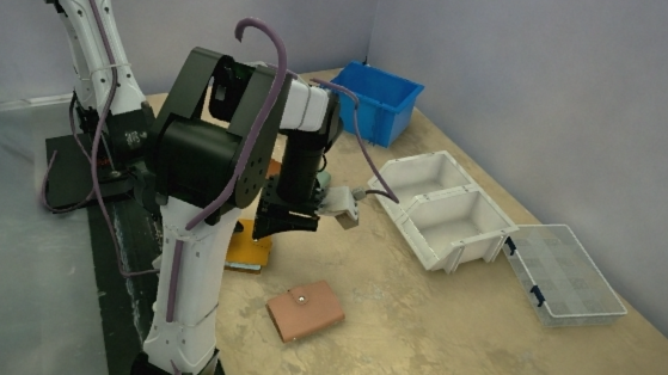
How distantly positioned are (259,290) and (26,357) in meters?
0.345

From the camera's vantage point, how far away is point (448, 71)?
114.3 cm

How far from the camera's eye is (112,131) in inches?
23.80

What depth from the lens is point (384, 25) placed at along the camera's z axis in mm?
1343

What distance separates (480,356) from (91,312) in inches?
23.95

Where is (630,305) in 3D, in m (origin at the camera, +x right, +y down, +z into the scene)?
(0.526, 0.211, 0.828)

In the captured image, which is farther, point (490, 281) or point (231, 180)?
point (490, 281)

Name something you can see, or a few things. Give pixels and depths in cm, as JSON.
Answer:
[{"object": "pink card holder", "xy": [314, 313], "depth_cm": 70.7}, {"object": "clear plastic compartment case", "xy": [539, 262], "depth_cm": 82.8}]

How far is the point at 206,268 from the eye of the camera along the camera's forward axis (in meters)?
0.412

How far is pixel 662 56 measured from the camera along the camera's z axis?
2.369 ft

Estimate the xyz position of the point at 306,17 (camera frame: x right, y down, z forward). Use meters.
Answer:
(-0.079, -0.473, 1.280)

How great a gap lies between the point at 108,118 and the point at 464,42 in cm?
80.7

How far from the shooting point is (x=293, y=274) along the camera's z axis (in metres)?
0.785

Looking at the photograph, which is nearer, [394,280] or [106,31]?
[106,31]

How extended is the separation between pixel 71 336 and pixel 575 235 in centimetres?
91.6

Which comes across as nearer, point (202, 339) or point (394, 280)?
point (202, 339)

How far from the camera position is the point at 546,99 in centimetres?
91.5

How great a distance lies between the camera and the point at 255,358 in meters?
0.659
